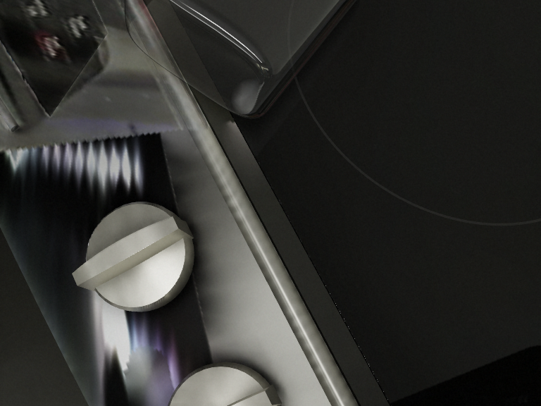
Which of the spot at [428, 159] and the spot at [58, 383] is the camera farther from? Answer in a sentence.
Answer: Looking at the spot at [428, 159] and the spot at [58, 383], the one further back is the spot at [58, 383].
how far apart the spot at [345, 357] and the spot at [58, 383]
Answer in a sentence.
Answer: The distance of the spot at [345, 357] from the spot at [58, 383] is about 955 mm.
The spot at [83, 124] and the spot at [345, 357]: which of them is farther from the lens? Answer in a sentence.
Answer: Comparing the spot at [83, 124] with the spot at [345, 357], the object at greater depth is the spot at [83, 124].
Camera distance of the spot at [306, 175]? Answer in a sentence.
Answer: The camera sees the spot at [306, 175] at a depth of 314 mm.
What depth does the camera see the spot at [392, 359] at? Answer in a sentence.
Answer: The estimated depth of the spot at [392, 359] from the camera is 287 mm.
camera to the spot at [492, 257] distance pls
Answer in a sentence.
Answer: The spot at [492, 257] lies at roughly 315 mm from the camera.
